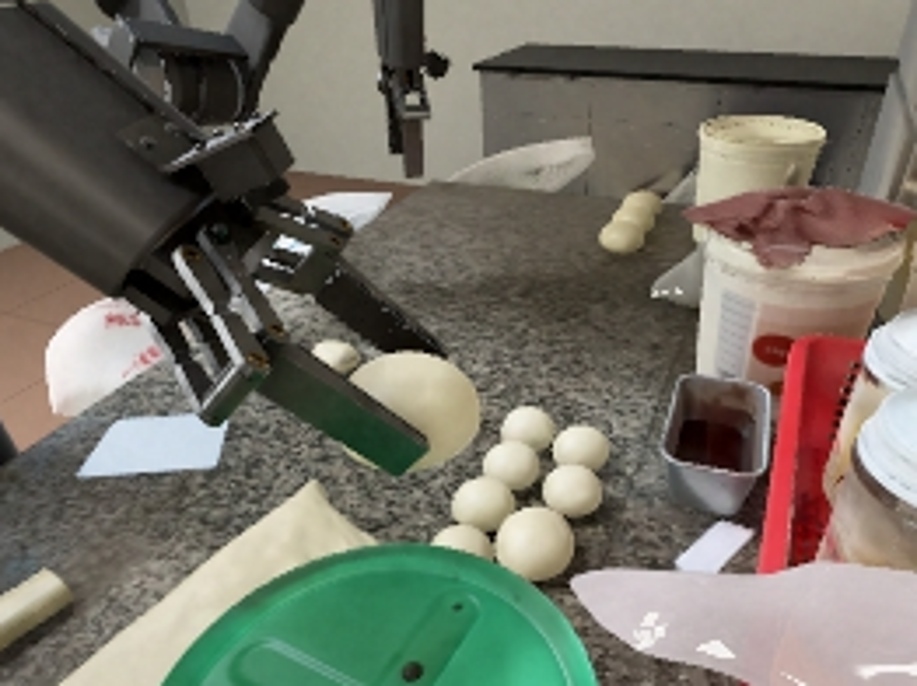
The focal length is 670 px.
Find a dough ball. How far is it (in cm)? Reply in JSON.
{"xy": [418, 376], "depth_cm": 28.2}
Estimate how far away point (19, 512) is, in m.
0.613
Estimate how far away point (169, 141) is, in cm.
23.8
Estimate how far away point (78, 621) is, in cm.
51.5
